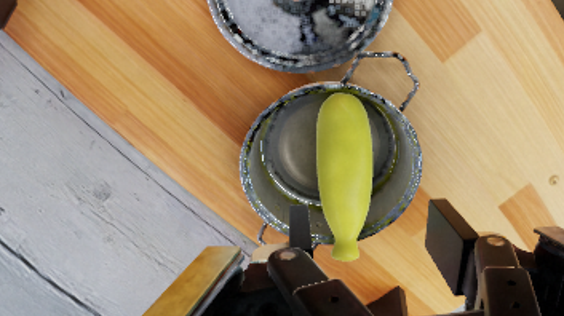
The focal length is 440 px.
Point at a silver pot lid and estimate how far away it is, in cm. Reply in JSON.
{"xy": [272, 5], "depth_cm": 21.7}
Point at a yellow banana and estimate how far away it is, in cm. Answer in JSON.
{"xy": [349, 142], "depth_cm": 22.5}
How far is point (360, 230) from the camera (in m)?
0.249
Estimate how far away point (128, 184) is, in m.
0.243
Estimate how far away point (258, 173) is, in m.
0.260
